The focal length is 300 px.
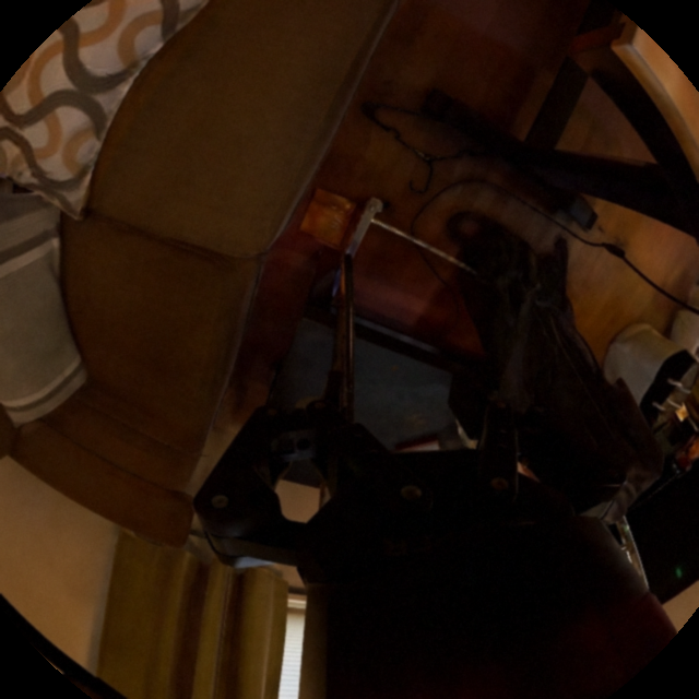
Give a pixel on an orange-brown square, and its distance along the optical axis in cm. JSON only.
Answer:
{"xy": [324, 204], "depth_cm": 76.1}

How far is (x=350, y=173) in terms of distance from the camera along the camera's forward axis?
0.736 metres

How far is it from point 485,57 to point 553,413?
3.213 feet

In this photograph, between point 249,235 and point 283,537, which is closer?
point 283,537

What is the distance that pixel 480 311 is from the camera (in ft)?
2.483

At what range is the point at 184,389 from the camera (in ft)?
1.909

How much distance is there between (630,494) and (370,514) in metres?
0.702

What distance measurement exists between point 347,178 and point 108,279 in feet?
2.142

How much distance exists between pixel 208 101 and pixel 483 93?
74.2 cm

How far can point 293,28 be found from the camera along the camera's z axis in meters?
0.231

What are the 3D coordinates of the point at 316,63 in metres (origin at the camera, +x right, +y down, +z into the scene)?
(-0.045, -0.384, 0.270)

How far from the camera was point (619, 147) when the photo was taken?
0.566 metres

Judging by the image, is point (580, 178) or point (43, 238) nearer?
point (43, 238)

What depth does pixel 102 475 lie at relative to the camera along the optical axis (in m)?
0.585

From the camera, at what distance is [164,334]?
1.632ft

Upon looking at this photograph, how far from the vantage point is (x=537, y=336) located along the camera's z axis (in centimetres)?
65.3

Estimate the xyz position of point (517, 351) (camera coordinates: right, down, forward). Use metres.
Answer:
(0.376, 0.004, 0.599)

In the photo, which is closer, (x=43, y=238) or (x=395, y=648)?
(x=395, y=648)
